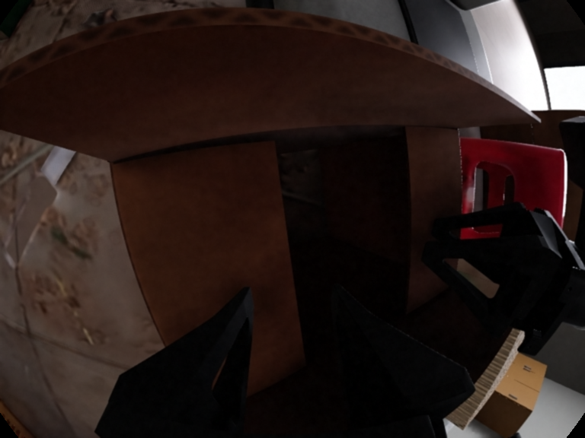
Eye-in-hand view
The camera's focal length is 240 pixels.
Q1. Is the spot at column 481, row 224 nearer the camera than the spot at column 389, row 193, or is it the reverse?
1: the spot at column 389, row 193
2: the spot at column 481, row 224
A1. 2

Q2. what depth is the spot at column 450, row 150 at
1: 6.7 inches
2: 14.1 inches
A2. 1

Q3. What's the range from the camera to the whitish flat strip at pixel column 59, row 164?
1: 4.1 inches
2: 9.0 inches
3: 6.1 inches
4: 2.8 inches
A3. 2

